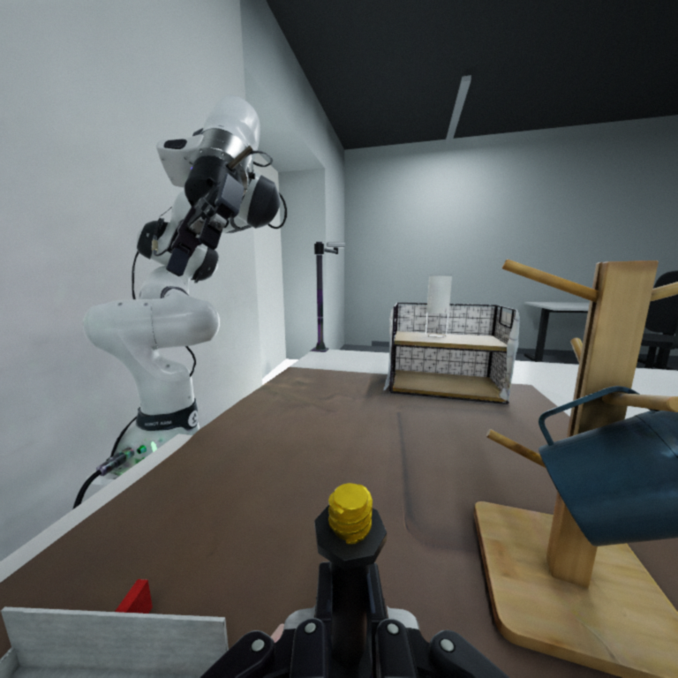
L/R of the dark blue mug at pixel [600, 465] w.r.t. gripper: right
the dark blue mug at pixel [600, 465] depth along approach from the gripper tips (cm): 6.0
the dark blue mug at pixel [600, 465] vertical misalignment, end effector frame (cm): up by 4.0
